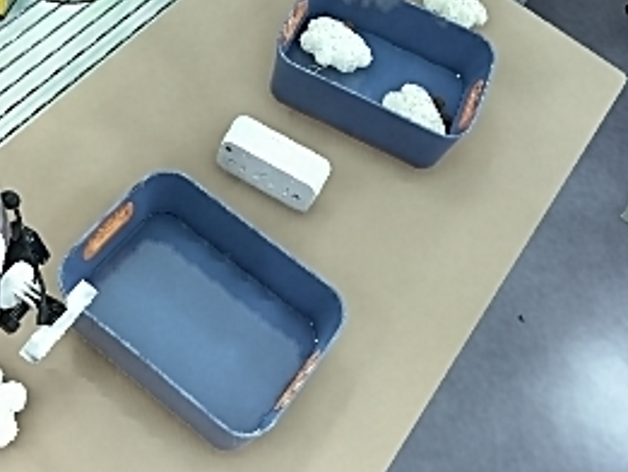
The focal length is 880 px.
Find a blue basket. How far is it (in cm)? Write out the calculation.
Location: (215, 347)
Opposite edges: (98, 221), (300, 389)
Size in the image = √((300 - 98)² + (389 - 221)²) = 263 px
Real size ≈ 28.6 cm
Depth = focal length × real size / size in the image = 880 × 28.6 / 263 = 95.7 cm
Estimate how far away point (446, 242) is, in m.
1.155
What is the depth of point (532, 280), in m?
2.191
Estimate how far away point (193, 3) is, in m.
1.295
